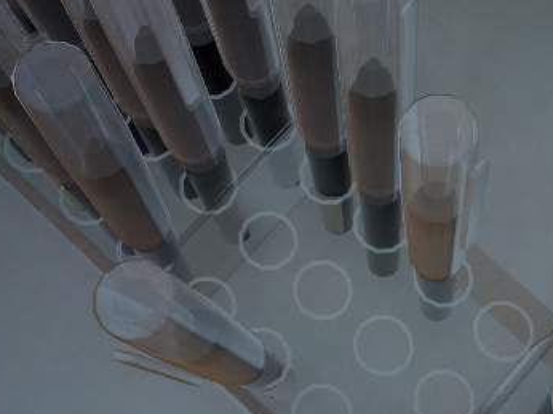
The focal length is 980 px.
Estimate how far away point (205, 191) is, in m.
0.216
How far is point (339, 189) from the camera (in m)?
0.226
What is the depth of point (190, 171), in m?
0.205
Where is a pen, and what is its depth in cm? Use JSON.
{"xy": [155, 69], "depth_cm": 15.6}
